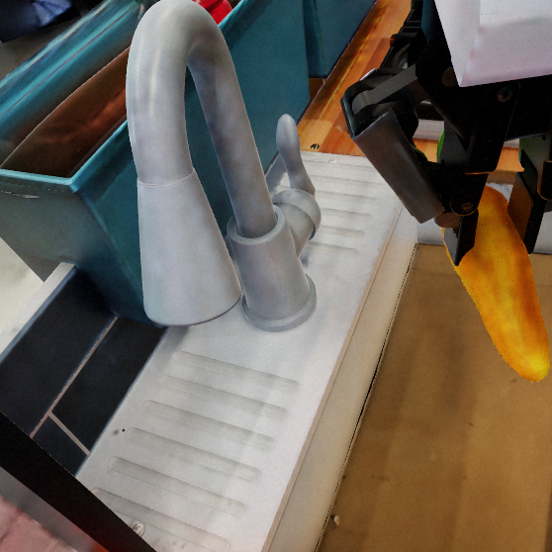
Along the depth axis, the toy carrot at (x=499, y=290) lies beyond the grey faucet spout at (x=180, y=270) by 4.4 centimeters.
As far as I can tell, the faucet handle at (x=283, y=139) is 34.2 centimeters from the camera.
In the depth comparison of the spot at pixel (x=499, y=46) and the spot at pixel (x=510, y=169), the closer one is the spot at pixel (x=499, y=46).
The z-distance from the camera to the spot at pixel (x=547, y=153) is 22.2 centimeters.
The distance between the lens and the spot at pixel (x=40, y=422) is 30.3 centimeters.
The spot at pixel (x=329, y=326) lies at roughly 36.7 centimeters from the camera.
A straight line from the toy carrot at (x=499, y=290) to the grey faucet spout at (x=180, y=270) would be 13.9 centimeters long.
